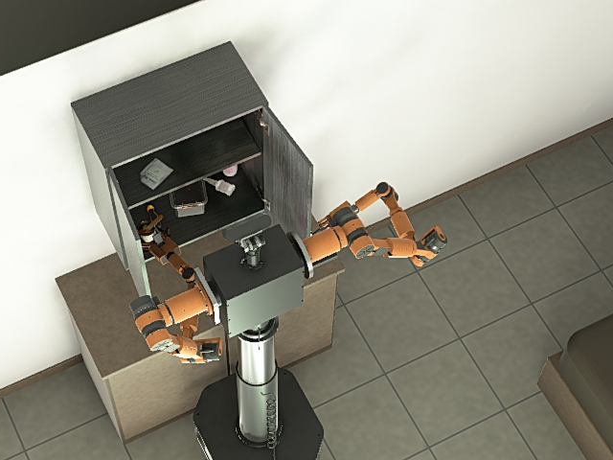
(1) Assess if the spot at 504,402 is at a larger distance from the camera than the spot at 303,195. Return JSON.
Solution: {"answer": true}
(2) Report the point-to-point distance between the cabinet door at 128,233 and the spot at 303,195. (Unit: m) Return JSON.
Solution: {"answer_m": 0.62}
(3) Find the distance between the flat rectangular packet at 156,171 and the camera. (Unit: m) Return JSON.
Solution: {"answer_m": 4.56}
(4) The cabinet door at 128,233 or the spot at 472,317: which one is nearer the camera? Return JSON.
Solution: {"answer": "cabinet door at 128,233"}
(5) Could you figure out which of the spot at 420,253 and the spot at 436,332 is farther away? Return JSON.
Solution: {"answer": "spot at 436,332"}
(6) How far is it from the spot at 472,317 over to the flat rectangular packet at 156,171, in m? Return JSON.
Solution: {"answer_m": 2.05}
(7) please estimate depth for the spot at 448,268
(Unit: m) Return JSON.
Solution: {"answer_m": 6.12}
